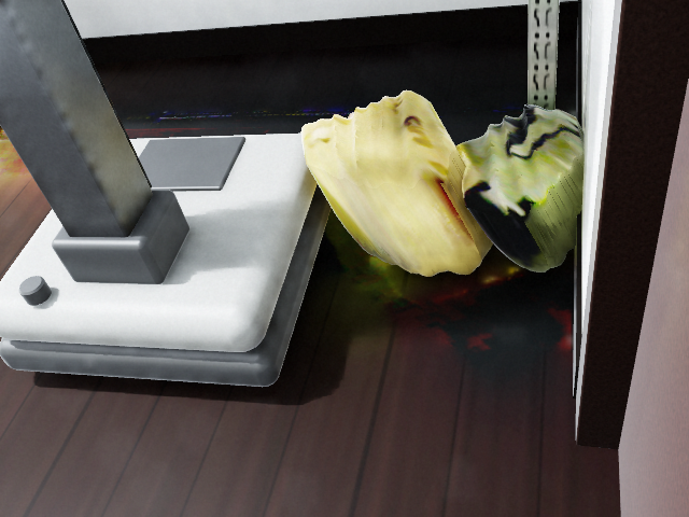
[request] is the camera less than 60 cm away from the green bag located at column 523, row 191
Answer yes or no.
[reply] No.
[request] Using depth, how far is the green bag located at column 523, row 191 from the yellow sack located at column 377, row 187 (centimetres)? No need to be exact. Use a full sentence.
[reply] The Euclidean distance from the green bag located at column 523, row 191 to the yellow sack located at column 377, row 187 measures 23 cm.
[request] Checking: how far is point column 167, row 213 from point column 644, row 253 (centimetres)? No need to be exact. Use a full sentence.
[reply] In the real scene, point column 167, row 213 and point column 644, row 253 are separated by 67 cm, point to point.
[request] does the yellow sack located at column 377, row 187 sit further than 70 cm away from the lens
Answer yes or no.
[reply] Yes.
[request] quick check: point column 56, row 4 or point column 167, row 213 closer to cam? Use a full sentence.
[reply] The nearer to the camera, of point column 56, row 4 and point column 167, row 213, is point column 56, row 4.
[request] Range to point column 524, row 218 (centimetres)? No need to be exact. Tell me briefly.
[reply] The camera depth at point column 524, row 218 is 107 cm.
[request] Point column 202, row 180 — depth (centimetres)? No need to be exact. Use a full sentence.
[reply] From the viewpoint of this photo, point column 202, row 180 is 120 cm away.
